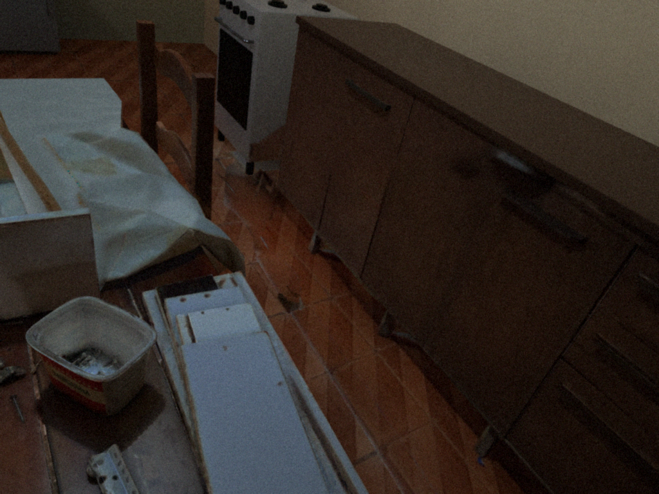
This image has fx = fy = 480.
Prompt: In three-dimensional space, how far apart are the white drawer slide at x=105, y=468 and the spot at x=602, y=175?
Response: 1.13 metres

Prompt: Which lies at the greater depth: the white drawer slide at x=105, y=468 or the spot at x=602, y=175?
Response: the spot at x=602, y=175

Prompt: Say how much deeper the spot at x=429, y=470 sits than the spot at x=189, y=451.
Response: 0.91 metres

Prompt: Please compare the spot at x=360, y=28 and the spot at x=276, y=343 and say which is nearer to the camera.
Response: the spot at x=276, y=343

